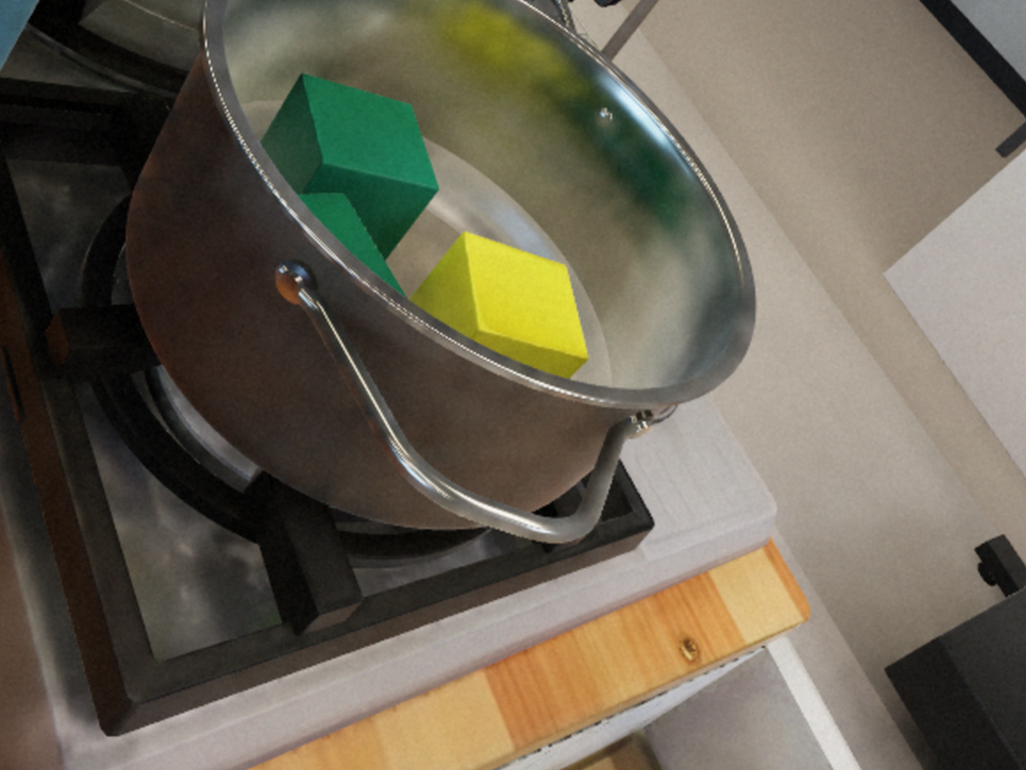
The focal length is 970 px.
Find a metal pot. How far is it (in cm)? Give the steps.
Position in the image: (236, 239)
Endpoints: (199, 39), (637, 437)
Size in the image = √((637 - 199)² + (437 - 39)²) = 592 px
Real size ≈ 10.1 cm
Distance = focal length · real size / size in the image = 970 · 10.1 / 592 = 16.5 cm
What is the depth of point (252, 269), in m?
0.16
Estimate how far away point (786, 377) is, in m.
1.56
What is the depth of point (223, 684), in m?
0.17
